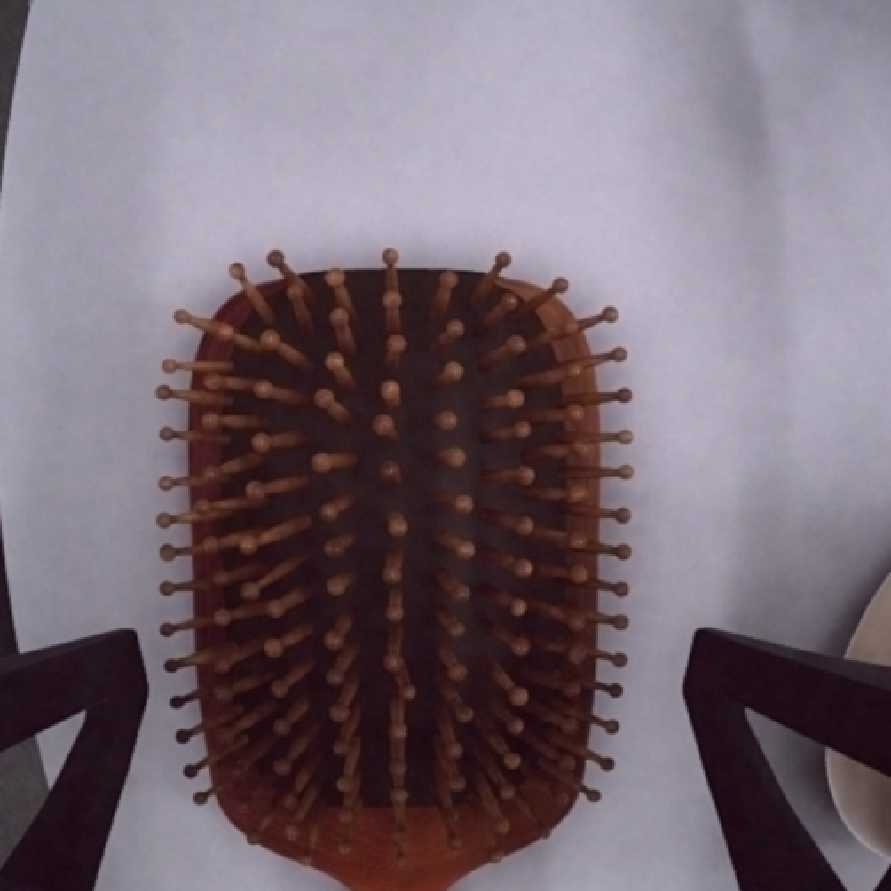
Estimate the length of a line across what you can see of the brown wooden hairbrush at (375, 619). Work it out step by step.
True size ≈ 8.2 cm
Edge pixels: (181, 622), (626, 616)
Size in the image = √((626 - 181)² + (622 - 616)²) = 445 px
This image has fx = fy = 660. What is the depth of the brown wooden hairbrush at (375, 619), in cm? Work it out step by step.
Distance from the camera = focal length · true size / size in the image = 660 · 8.2 / 445 = 12.2 cm
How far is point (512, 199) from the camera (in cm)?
13.9
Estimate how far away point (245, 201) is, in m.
0.138
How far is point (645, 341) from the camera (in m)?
0.141
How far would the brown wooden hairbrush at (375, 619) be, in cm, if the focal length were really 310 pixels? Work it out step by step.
Distance from the camera = focal length · true size / size in the image = 310 · 8.2 / 445 = 5.7 cm
